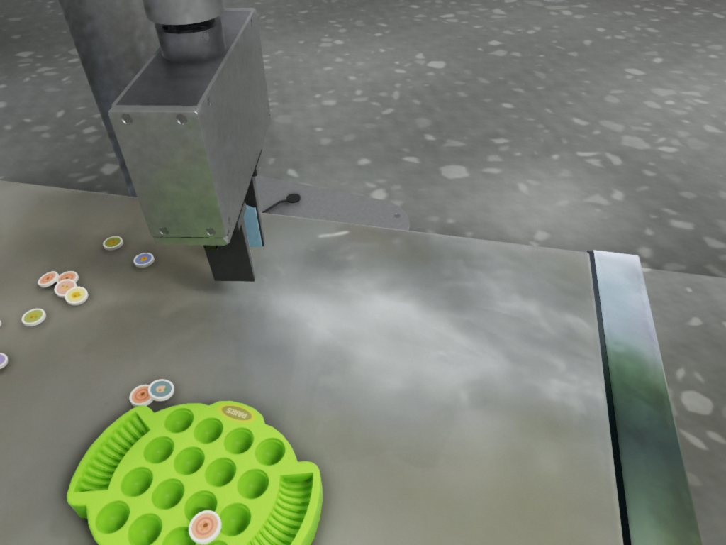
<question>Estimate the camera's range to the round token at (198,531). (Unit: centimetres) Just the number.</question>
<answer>29.4</answer>
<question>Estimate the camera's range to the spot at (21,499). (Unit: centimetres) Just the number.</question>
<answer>32.9</answer>
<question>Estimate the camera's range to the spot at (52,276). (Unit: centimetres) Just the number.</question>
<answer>46.6</answer>
